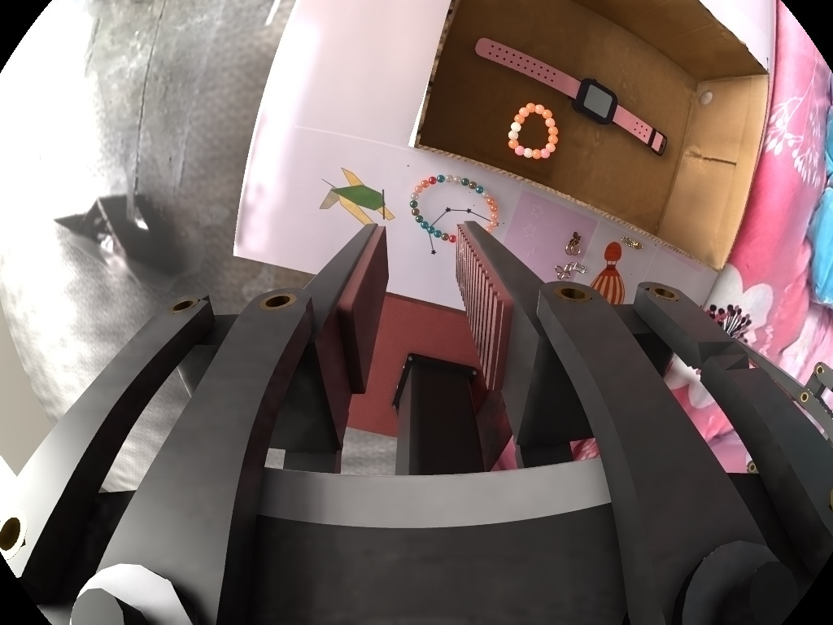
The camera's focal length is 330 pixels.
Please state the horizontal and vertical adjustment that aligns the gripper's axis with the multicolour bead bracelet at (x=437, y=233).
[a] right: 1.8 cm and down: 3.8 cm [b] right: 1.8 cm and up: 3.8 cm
a
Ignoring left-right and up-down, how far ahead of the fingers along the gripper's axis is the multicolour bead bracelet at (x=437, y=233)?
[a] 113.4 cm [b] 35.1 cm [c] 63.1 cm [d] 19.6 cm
d
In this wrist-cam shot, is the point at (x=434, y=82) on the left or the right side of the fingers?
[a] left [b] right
b
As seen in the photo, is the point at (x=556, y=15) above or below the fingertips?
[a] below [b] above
b
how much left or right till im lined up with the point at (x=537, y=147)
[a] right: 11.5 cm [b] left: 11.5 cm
a
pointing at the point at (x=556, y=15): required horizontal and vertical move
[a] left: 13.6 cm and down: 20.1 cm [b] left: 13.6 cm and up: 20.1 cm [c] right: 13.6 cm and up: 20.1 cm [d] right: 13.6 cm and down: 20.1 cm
c
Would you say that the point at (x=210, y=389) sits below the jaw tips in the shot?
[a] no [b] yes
b
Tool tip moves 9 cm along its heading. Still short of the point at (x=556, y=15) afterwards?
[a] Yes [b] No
a
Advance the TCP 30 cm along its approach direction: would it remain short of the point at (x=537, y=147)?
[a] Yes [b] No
b
